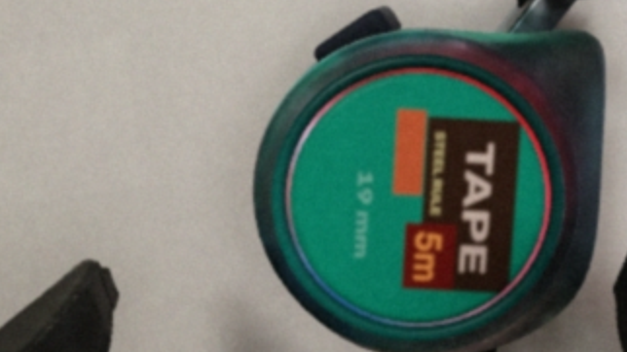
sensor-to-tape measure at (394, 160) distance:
0.097 metres
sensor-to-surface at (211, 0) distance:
0.137 metres
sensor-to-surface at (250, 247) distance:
0.151 metres
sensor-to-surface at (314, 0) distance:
0.134 metres
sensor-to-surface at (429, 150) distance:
0.096 metres
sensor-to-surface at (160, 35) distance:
0.141 metres
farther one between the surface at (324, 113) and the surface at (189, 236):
the surface at (189, 236)
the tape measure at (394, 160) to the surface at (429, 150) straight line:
0.006 metres
